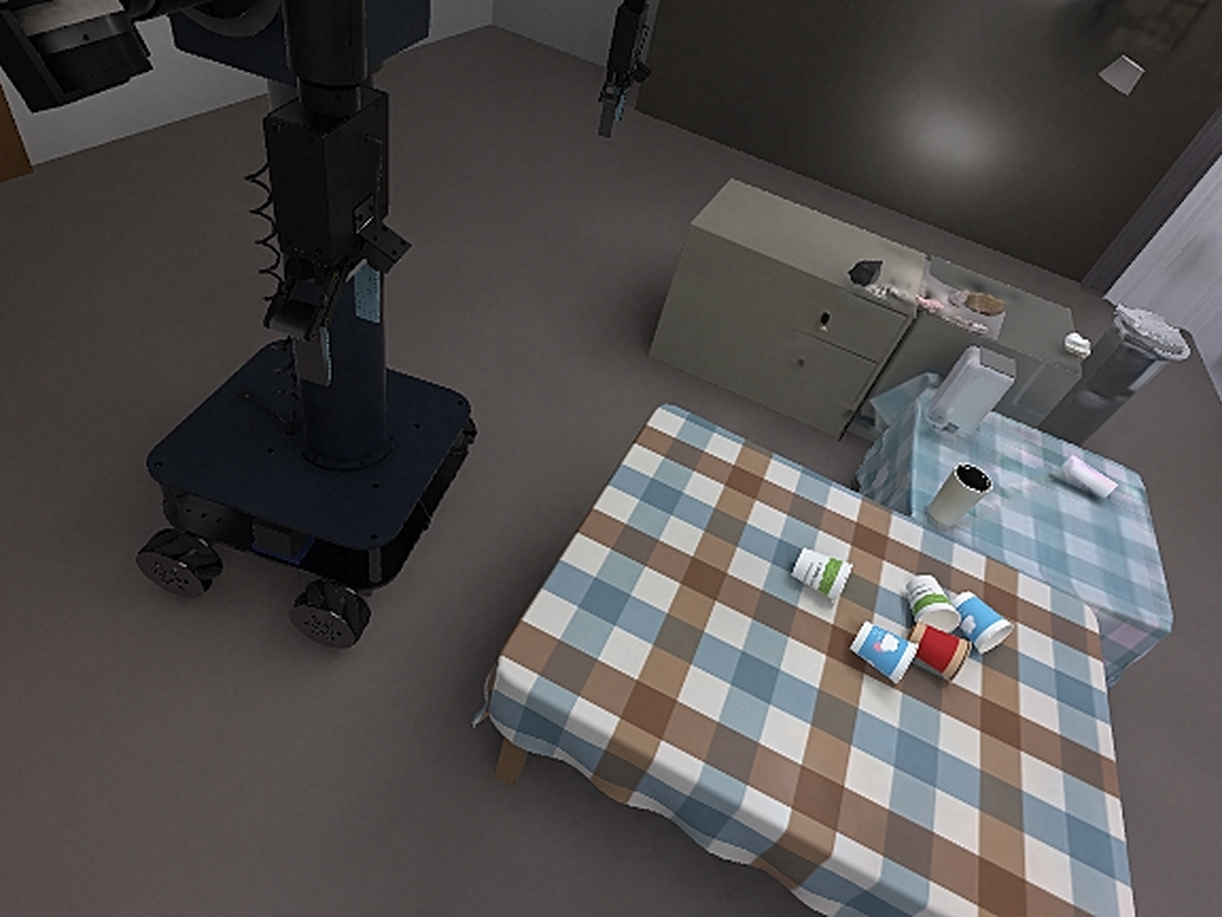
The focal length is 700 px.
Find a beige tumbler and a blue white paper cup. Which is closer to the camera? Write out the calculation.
Beige tumbler: pixel (968, 491), depth ~ 140.9 cm
Blue white paper cup: pixel (981, 627), depth ~ 115.1 cm
Compare the depths: 115.1 < 140.9
Closer: blue white paper cup
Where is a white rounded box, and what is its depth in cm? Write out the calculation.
Position in the image: (993, 376)
Endpoints: (942, 426), (999, 354)
Size in pixels = sqrt((999 - 942)**2 + (426 - 354)**2) = 92 px
Actual size ~ 20.9 cm
Distance from the camera = focal length * actual size / size in pixels = 700 * 20.9 / 92 = 159.0 cm
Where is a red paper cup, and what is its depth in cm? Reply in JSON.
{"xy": [949, 656], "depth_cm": 109.0}
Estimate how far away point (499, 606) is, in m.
1.549
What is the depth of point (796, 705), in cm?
103.6
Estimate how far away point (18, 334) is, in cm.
180.0
